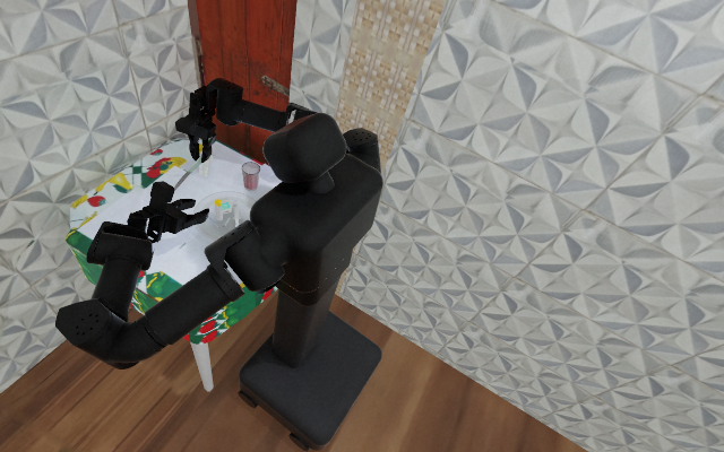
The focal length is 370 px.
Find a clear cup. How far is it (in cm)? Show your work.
Position in the image: (251, 184)
Endpoints: (251, 161), (251, 190)
Apparent span = 190 - 161 = 29 px
Real span ~ 11.1 cm
Depth = focal length * real span / apparent span = 370 * 11.1 / 29 = 141.6 cm
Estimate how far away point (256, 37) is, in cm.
128.5
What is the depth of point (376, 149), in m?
1.034
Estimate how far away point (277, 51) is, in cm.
127.7
